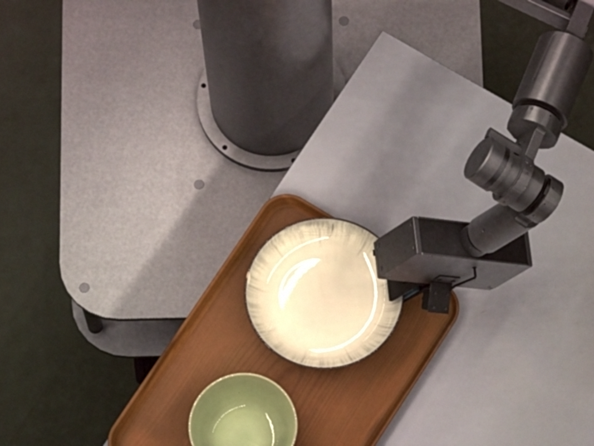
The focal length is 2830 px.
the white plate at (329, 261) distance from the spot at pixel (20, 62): 0.98 metres
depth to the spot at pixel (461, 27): 3.63 metres
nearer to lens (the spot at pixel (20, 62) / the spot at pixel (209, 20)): The spot at pixel (209, 20)
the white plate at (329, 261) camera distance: 3.24 metres
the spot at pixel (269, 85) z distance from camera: 3.34 metres
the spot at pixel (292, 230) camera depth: 3.24 metres
